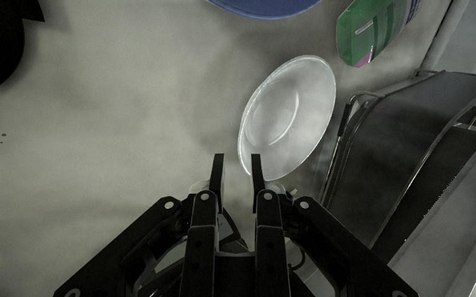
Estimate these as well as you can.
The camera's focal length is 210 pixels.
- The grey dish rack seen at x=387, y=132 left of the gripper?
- No
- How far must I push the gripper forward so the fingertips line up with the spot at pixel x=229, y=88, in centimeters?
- About 6.4cm
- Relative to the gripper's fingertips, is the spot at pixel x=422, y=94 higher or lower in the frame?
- Higher
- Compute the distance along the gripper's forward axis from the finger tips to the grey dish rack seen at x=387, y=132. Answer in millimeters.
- About 82mm
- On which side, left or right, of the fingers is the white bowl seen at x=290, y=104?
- Right
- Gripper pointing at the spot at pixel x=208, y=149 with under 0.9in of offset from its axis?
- No
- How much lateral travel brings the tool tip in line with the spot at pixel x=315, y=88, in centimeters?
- 8.8cm right
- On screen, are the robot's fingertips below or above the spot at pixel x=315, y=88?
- Below
